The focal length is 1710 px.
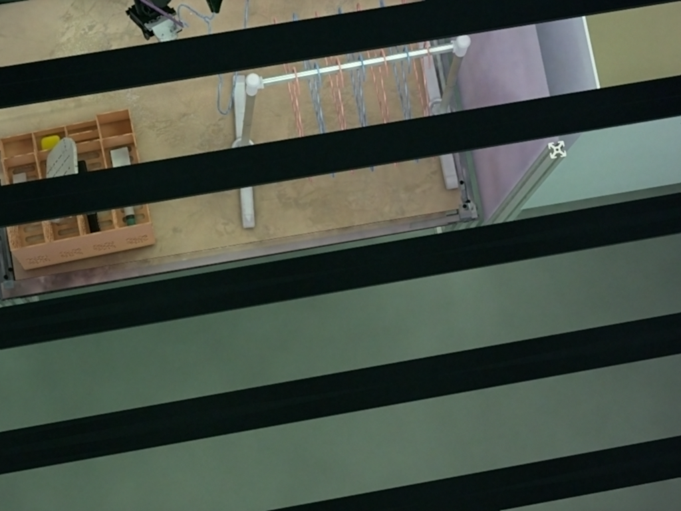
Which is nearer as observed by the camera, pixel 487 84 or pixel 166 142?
pixel 487 84

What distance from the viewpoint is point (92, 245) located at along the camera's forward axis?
4.02 m

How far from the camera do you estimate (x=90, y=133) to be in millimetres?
4155

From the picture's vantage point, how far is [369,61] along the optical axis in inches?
145.69

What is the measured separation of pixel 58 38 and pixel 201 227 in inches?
23.41

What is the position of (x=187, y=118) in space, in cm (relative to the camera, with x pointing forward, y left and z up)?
(422.7, 37.9, 33.9)

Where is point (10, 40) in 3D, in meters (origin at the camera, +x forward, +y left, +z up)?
(4.232, 0.817, 0.532)

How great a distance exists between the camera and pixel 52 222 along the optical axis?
13.645 feet

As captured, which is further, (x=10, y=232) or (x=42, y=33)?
(x=42, y=33)

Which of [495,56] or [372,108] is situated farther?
[372,108]

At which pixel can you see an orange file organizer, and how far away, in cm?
(36, 253), 397.0 cm

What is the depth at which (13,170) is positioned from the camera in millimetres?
4179

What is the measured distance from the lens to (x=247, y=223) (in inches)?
164.53

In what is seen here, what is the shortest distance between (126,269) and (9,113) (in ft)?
1.58

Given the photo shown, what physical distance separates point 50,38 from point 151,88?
281 millimetres

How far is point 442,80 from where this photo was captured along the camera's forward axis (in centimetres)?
429.9

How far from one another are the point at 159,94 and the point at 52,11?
340 mm

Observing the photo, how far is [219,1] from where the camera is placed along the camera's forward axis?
3996 millimetres
